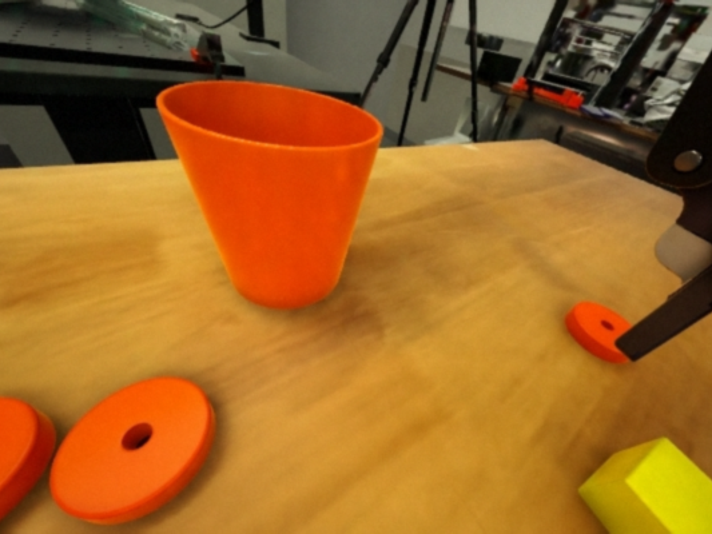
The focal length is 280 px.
The distance from the camera to the orange cup @ <303, 190> is 9.2 centimeters.
The distance from the camera to pixel <8, 235> is 15.9 centimeters.
The distance from the camera to the orange disc @ <98, 479> is 8.2 centimeters.
The distance from the camera to pixel <72, 108> is 31.2 centimeters.
The distance from the camera to pixel <6, 115> is 124.5 centimeters.
The distance from the camera to pixel <139, 104> is 34.4 centimeters.
Of pixel <661, 417> and pixel <128, 91>, the shallower in depth is pixel <661, 417>.
The distance of the orange disc @ <98, 479> from pixel <72, 108> is about 38.3 centimeters.
